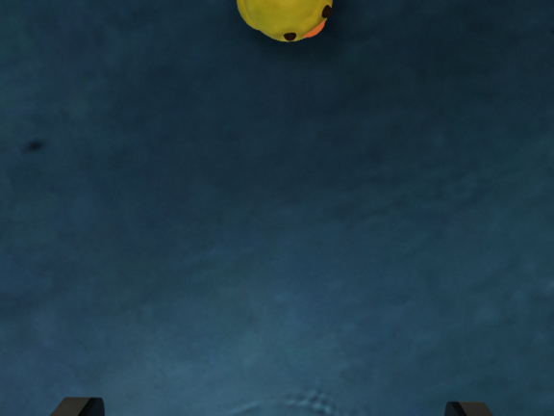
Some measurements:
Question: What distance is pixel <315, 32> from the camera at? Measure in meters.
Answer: around 0.263 meters

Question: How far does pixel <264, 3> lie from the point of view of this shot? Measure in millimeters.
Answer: around 252 millimeters

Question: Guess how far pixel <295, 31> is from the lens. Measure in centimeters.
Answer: around 25.9 centimeters

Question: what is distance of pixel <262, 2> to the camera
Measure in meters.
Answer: around 0.253 meters

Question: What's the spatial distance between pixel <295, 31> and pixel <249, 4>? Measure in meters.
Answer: around 0.018 meters

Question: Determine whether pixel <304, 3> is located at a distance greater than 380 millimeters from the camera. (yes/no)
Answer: no

